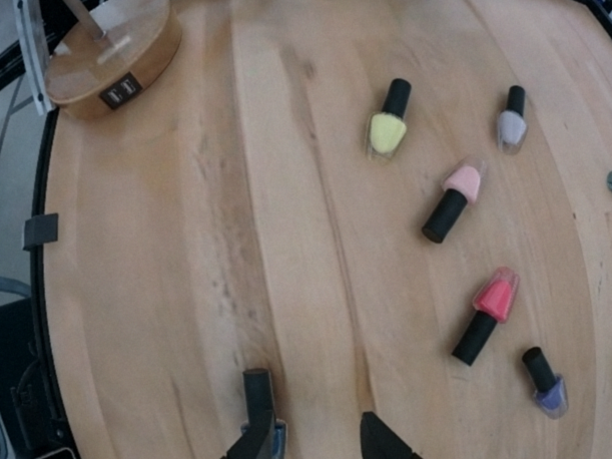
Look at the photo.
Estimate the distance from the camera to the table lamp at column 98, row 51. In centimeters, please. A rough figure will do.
18

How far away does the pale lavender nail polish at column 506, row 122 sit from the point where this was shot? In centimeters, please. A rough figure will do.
17

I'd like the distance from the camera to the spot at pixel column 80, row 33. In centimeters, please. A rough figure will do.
19

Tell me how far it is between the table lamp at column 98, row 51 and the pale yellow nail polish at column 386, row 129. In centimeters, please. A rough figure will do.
23

